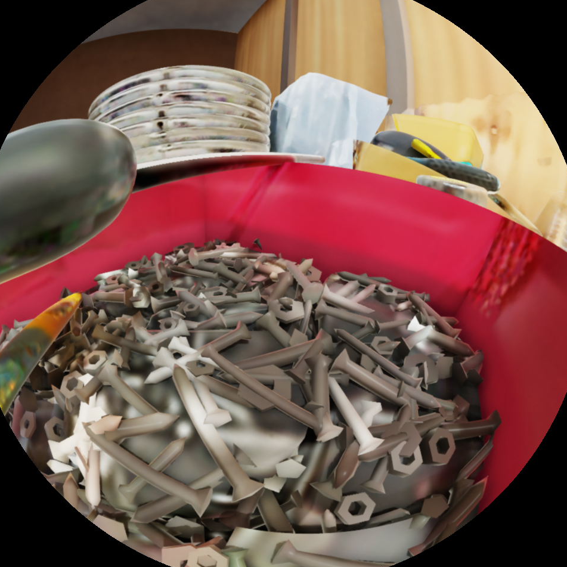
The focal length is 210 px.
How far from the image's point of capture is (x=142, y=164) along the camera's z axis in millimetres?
29

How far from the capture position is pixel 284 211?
0.279 feet

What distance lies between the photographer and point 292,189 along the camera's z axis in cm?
8.0

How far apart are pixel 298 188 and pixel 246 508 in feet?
0.318

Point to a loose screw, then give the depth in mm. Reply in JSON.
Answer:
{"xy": [316, 288], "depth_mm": 61}

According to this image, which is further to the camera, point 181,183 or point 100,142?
point 181,183

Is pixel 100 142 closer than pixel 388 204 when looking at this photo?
Yes

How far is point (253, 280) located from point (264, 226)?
30mm

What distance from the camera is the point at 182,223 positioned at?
95 millimetres

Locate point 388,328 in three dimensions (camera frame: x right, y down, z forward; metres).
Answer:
(0.030, 0.013, 0.055)

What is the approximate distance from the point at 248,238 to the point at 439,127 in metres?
0.414

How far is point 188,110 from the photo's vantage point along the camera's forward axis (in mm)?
184

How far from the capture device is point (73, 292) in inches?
2.17

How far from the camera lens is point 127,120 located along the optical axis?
0.521 ft

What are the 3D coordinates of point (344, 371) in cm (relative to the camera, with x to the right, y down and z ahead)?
(1.3, 1.8, 4.0)

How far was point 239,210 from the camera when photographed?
0.316 feet

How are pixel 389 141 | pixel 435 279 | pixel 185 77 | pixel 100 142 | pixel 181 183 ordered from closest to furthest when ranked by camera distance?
pixel 100 142
pixel 435 279
pixel 181 183
pixel 185 77
pixel 389 141

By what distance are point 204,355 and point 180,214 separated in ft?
0.261
